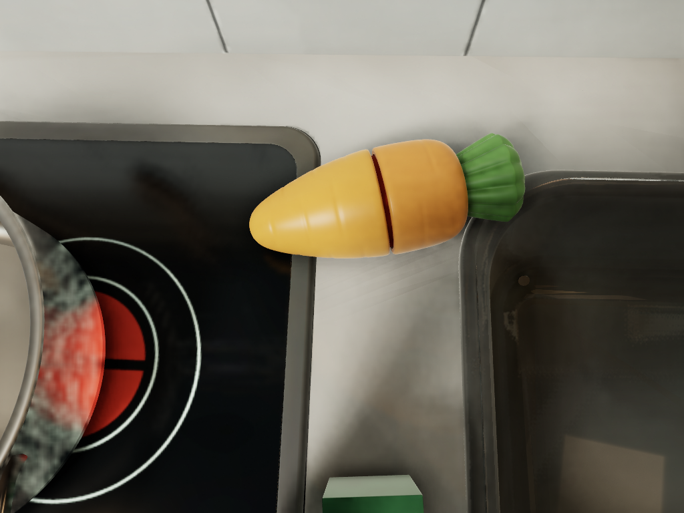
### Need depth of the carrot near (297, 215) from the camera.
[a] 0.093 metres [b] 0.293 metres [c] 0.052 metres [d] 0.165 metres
d

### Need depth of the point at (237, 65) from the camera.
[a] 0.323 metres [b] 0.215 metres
b

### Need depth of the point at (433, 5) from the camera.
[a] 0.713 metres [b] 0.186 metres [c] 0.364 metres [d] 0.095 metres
b

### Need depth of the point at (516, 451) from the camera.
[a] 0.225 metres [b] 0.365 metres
a

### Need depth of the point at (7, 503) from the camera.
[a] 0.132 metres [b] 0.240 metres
a

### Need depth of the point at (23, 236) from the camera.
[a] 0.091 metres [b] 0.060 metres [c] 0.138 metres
c

